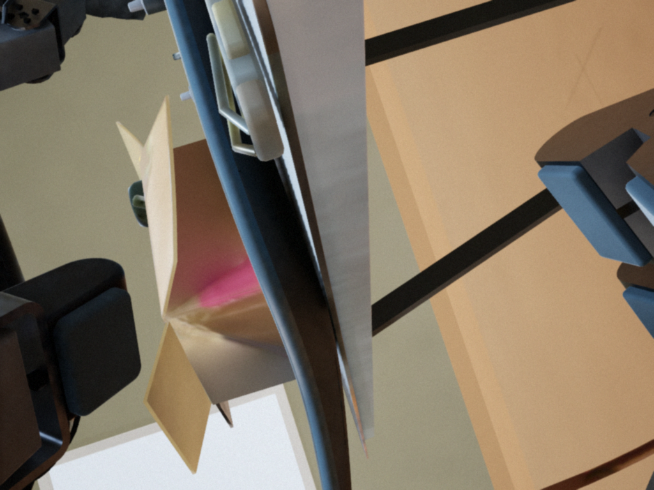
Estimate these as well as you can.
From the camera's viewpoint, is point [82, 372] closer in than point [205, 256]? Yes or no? Yes.
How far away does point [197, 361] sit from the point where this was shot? Approx. 24.6 in.
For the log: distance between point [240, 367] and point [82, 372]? Approx. 19.8 in.
